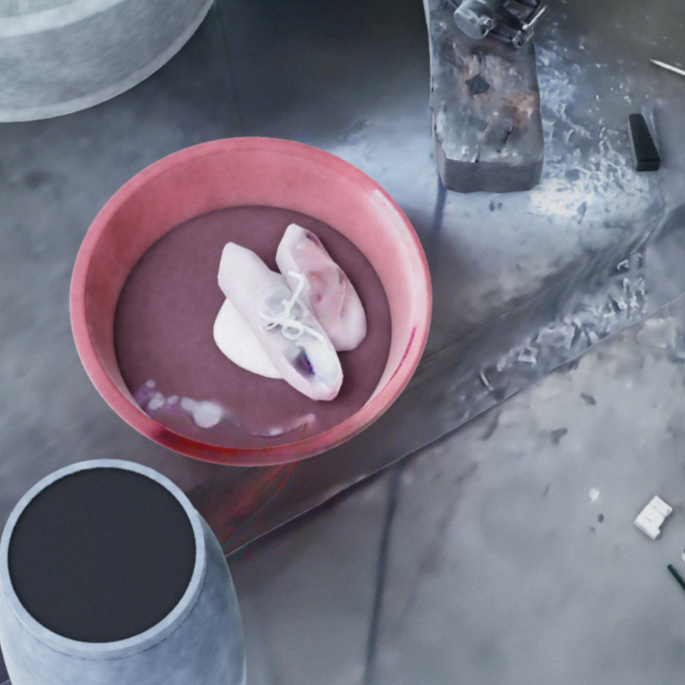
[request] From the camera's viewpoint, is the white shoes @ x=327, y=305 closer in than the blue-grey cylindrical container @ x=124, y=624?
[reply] no
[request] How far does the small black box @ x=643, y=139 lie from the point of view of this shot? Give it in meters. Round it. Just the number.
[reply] 4.7
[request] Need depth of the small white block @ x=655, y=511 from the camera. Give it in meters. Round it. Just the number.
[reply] 4.5
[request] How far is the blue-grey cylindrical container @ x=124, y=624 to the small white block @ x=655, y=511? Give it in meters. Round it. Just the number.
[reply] 1.0
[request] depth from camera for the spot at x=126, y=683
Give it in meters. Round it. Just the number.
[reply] 3.8
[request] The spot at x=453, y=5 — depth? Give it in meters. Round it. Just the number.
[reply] 4.7
